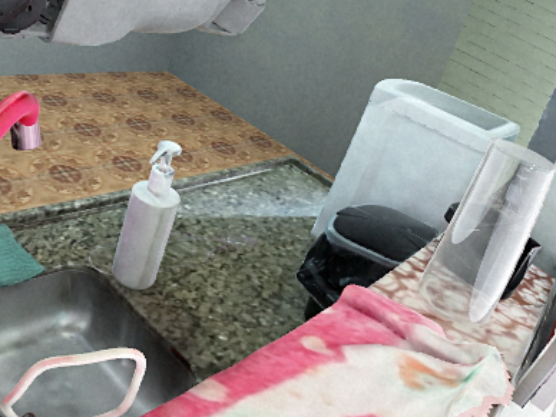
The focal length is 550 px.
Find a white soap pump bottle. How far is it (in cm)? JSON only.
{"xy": [146, 255], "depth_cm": 81.7}
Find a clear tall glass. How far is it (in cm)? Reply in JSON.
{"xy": [510, 178], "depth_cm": 45.8}
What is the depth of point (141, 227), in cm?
79.7
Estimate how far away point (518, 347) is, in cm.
47.6
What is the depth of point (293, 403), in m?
0.349
